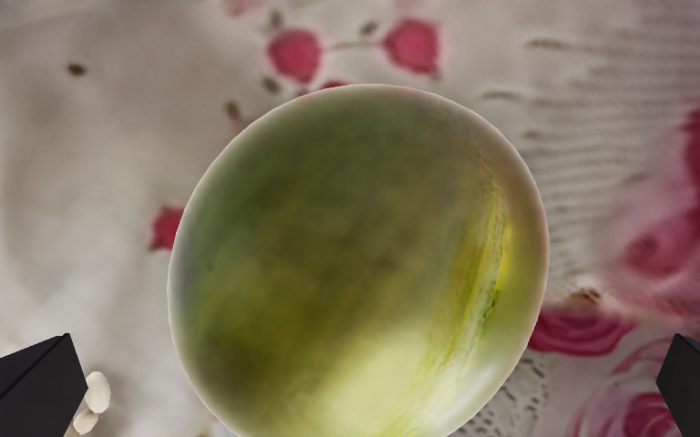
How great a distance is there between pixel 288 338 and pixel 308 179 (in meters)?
0.022

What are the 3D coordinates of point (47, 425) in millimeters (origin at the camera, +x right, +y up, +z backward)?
(-41, -28, -81)

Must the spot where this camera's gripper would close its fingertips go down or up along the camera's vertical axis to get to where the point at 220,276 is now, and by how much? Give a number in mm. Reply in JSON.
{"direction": "up", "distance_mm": 18}

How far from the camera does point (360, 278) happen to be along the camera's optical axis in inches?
3.17

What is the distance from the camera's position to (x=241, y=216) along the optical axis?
0.284ft

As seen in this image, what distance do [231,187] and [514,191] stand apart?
4.4 cm

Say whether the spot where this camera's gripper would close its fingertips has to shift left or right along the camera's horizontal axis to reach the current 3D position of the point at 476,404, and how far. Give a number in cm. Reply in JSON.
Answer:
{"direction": "right", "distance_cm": 1.7}

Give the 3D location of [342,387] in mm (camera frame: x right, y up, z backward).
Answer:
(-1, -24, -83)

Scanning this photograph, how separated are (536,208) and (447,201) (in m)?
0.019

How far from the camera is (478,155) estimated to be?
89 mm

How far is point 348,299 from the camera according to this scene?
0.080 metres

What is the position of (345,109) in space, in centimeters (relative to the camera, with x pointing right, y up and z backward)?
(-0.1, 1.7, -9.0)

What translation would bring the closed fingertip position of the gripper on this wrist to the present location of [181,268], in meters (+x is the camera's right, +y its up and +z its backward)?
(-0.030, 0.018, -0.003)

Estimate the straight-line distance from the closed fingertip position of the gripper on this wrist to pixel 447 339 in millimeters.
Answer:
16

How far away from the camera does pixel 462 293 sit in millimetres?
84

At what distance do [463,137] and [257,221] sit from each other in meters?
0.034

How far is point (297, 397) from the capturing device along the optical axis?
0.085 m

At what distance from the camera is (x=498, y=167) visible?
9.0 centimetres

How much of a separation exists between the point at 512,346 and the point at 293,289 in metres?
0.037

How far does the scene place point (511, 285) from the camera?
0.089 meters

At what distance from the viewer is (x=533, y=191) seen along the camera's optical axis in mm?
96
